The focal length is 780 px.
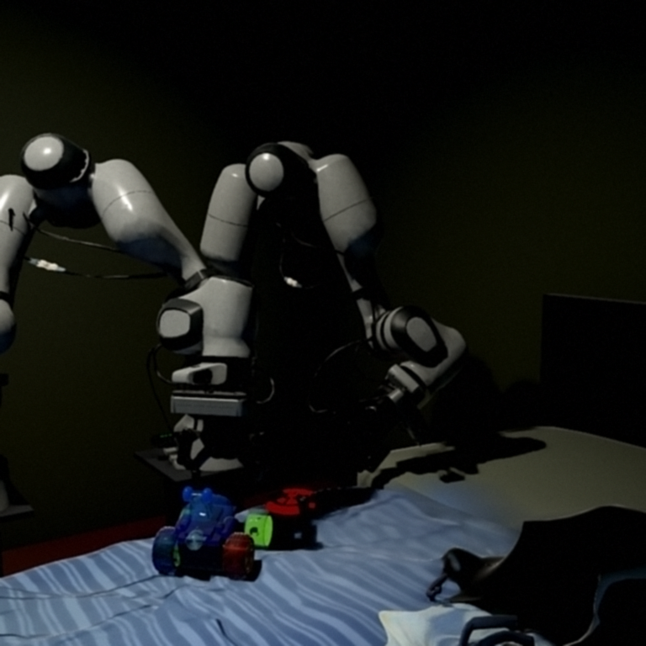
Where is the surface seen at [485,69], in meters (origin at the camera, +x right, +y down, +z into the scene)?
(0.437, -0.681, 2.087)

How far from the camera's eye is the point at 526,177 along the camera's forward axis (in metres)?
2.001

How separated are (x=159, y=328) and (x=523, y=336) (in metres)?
1.107

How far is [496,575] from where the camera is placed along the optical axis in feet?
3.350

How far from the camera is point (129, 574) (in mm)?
1185

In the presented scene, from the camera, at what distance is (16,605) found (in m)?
1.082

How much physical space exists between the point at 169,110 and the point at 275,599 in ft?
5.662

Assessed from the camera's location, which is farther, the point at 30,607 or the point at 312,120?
the point at 312,120

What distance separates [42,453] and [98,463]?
17.8 centimetres

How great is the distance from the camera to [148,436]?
2.495m

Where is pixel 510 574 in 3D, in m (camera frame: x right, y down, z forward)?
(0.241, 0.323, 0.997)

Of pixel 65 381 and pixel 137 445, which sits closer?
pixel 65 381

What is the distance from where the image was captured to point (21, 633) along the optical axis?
1.018 metres

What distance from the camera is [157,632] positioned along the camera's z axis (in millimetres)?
1027

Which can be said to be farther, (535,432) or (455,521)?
(535,432)

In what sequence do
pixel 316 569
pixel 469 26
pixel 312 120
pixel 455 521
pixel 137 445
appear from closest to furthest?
pixel 316 569 → pixel 455 521 → pixel 469 26 → pixel 137 445 → pixel 312 120

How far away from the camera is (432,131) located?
2.277 m

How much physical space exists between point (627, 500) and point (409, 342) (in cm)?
47.3

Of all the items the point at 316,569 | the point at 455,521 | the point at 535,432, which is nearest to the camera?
the point at 316,569

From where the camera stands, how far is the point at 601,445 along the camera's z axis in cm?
169.2

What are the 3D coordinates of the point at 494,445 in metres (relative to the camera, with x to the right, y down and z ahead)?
(0.373, 0.267, 1.691)

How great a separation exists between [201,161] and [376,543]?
158.2 centimetres

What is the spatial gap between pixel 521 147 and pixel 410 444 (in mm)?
991
